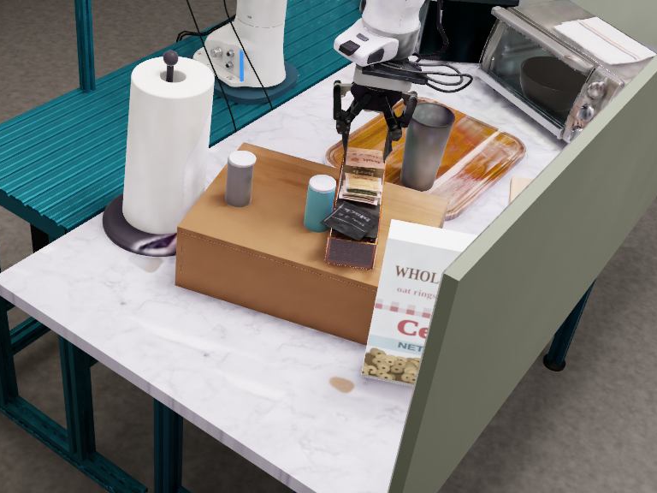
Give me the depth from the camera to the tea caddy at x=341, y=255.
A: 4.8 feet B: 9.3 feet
A: 4.8 feet
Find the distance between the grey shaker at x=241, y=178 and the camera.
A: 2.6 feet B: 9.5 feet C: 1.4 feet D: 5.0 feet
D: 5.0 feet
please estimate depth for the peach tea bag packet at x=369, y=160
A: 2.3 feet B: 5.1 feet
B: 5.1 feet
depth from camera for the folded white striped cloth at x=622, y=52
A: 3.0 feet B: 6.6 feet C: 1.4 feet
B: 6.6 feet
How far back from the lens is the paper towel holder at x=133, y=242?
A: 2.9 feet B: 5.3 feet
B: 5.3 feet
